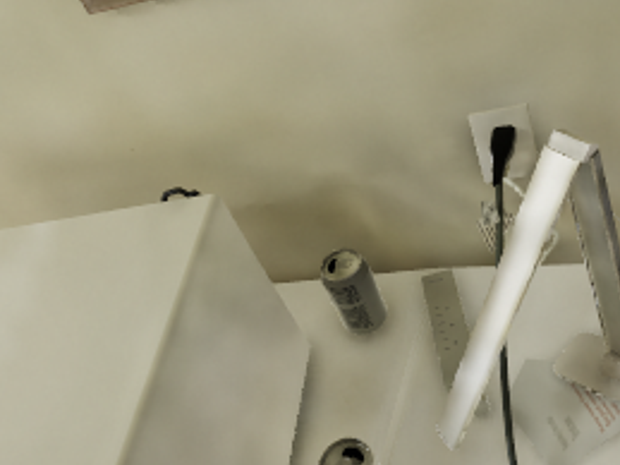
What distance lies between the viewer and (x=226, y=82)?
0.799 meters

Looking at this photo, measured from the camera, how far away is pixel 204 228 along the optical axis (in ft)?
2.272

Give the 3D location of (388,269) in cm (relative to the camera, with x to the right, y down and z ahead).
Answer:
(12.7, 5.8, 99.9)

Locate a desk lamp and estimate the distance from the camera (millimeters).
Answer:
(556, 173), 498 millimeters

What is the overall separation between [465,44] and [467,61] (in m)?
0.021

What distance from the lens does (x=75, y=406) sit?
580 millimetres

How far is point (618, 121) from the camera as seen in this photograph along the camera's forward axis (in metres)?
0.736

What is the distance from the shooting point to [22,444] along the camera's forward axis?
57.1 cm

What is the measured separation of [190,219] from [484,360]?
0.336 meters

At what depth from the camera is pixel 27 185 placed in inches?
39.24

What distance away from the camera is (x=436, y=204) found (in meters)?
0.884

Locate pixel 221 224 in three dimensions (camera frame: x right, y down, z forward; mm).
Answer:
(-91, -9, 722)

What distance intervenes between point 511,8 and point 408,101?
0.528 feet

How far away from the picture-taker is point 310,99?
794mm

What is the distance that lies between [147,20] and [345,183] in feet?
1.029
